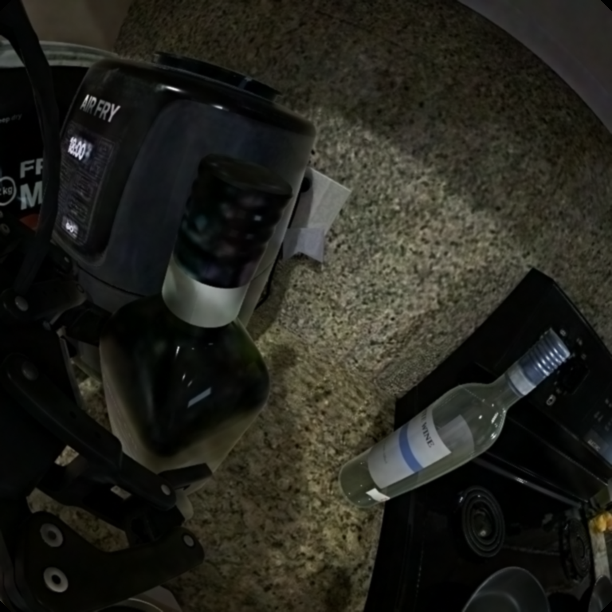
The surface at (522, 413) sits 38.1 centimeters from the camera.
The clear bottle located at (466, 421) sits 21.3 centimeters from the camera.
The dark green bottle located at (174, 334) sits 10.0 centimeters from the camera.
